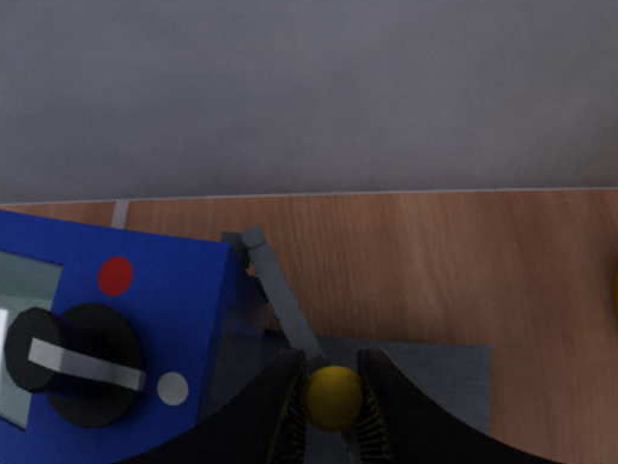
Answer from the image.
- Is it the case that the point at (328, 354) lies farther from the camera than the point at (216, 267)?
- Yes
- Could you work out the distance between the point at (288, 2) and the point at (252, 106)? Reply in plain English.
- The real-world distance between the point at (288, 2) and the point at (252, 106) is approximately 6.5 cm.
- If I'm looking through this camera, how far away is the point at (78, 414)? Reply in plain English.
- The distance between the lens and the point at (78, 414) is 9.7 cm.
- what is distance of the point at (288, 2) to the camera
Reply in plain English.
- The distance from the camera to the point at (288, 2) is 13.6 cm.
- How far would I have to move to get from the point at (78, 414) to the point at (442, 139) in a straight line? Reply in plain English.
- A string stretched from the point at (78, 414) to the point at (442, 139) would measure 21.9 cm.
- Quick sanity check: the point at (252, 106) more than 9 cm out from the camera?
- Yes
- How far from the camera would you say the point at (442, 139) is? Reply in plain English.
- The range from the camera to the point at (442, 139) is 21.5 cm.
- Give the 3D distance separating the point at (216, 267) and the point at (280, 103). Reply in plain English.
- A string stretched from the point at (216, 267) to the point at (280, 103) would measure 10.4 cm.
